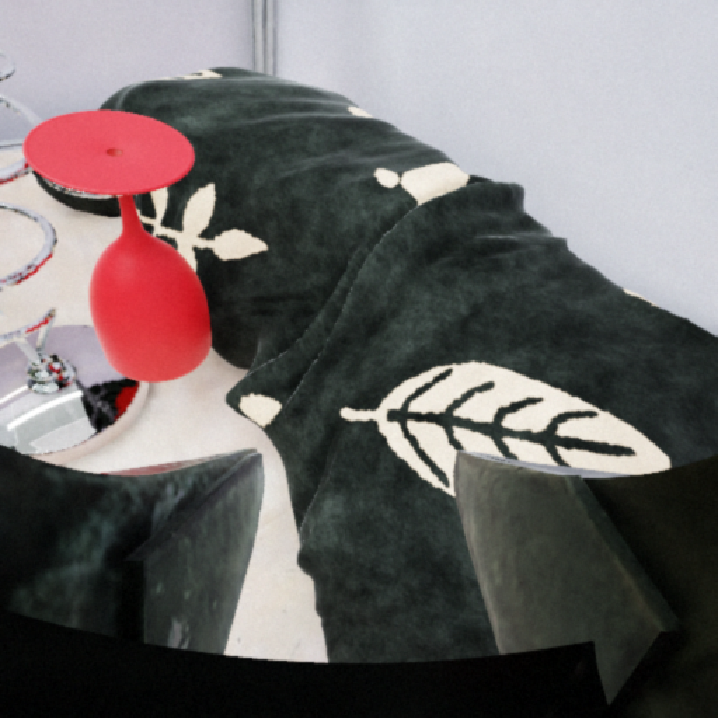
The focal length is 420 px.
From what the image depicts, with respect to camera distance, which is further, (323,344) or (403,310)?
(323,344)

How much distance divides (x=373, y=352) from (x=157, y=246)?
6.20 inches

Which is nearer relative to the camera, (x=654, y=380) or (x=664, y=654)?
(x=664, y=654)

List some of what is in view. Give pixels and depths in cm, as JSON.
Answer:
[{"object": "red wine glass", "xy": [160, 306], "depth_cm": 28.0}]

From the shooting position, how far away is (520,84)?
0.399 m

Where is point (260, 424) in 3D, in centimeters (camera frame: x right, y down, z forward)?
(-7.5, 4.9, 31.9)

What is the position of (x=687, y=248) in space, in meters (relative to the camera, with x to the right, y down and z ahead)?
(0.263, -0.088, 0.337)

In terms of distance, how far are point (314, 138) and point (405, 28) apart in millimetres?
242

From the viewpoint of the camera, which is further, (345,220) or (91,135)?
(345,220)

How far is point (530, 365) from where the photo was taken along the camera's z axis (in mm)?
269

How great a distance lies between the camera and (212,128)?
361mm

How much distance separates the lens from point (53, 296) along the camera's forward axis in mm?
458

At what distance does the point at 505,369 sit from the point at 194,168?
1.004 feet

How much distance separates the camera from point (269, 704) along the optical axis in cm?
1.7

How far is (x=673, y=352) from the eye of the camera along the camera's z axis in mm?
307

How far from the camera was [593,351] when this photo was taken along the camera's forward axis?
0.940 ft

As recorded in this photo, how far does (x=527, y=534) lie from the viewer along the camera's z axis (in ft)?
0.237

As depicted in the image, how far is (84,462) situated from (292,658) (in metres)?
0.233
